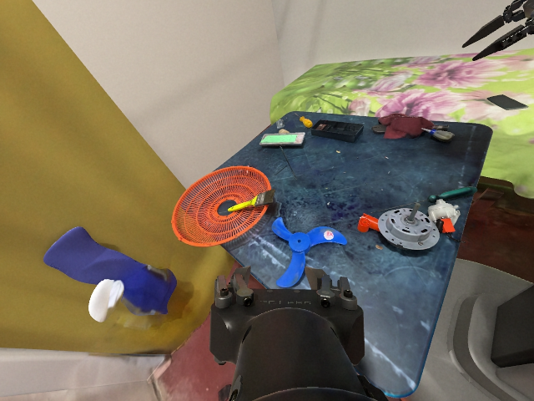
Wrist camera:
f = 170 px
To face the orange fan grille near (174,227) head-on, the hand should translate 288 millimeters left and 30 millimeters up.
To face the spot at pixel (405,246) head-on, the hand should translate 243 millimeters right and 8 millimeters up.
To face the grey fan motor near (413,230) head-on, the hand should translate 255 millimeters right and 39 millimeters up.
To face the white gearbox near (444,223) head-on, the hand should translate 341 millimeters right and 50 millimeters up.
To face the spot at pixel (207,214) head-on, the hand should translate 218 millimeters left and 69 millimeters up.
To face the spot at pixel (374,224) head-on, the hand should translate 224 millimeters right and 46 millimeters up.
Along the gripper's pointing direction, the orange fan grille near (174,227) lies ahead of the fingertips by 271 millimeters.
